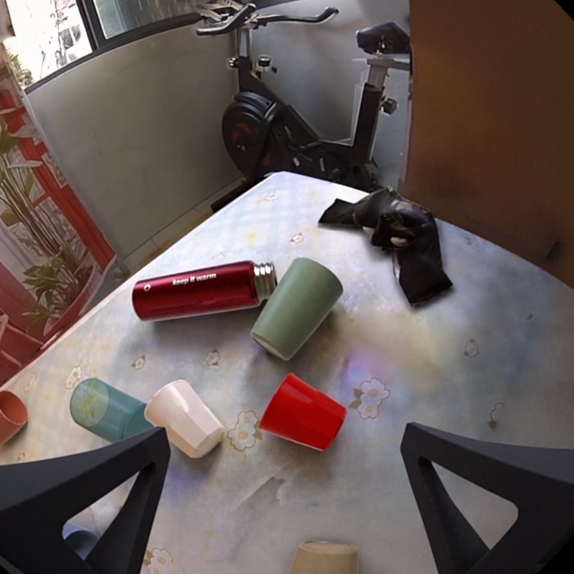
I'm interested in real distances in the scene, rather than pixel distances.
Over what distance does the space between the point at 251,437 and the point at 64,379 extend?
0.333 meters

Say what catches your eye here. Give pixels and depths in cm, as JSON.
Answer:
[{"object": "red thermos bottle", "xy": [175, 294], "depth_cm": 32.6}, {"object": "small white cup", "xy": [170, 411], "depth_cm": 22.9}, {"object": "red cup", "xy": [313, 408], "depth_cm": 22.1}, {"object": "reddish-brown cup", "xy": [1, 408], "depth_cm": 25.9}, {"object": "green cup", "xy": [318, 290], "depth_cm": 29.1}]

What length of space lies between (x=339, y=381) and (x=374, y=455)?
0.300 feet

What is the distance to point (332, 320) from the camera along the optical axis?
1.098 ft

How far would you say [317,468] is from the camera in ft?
0.754

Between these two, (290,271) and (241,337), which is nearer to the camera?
(290,271)

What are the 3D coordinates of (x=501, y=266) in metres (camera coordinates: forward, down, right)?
(0.337, -0.029, 0.338)

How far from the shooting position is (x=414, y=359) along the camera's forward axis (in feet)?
0.933

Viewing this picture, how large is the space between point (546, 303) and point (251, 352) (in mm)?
441

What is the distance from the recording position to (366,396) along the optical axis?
10.62 inches

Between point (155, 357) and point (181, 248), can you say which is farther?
point (181, 248)

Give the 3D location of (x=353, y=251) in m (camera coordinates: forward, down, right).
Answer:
(0.401, -0.053, 0.101)

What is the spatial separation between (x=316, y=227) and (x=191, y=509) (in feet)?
1.435

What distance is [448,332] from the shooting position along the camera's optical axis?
0.968 ft

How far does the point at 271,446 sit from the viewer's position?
0.250 meters

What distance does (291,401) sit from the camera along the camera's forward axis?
0.222 m

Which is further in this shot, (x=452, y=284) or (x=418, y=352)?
(x=452, y=284)

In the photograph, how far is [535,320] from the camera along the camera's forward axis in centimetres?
27.1
